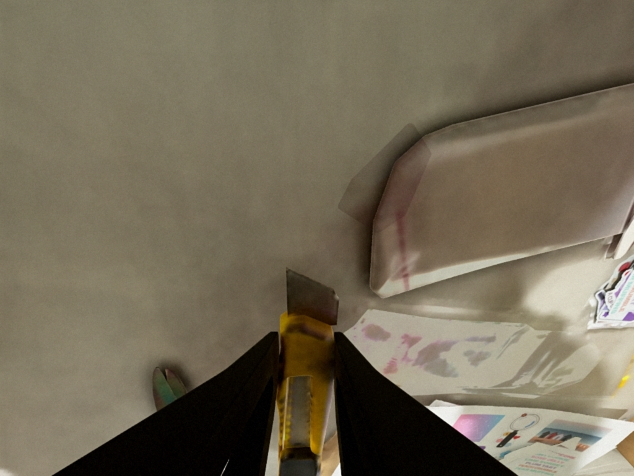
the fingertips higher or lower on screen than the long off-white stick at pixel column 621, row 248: lower
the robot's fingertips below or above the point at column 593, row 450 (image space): above
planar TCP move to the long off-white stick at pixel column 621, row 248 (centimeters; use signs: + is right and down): [+15.9, -2.1]
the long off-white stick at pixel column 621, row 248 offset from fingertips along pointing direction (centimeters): 4.8
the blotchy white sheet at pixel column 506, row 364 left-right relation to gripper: right
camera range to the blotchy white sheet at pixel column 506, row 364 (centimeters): 18.3
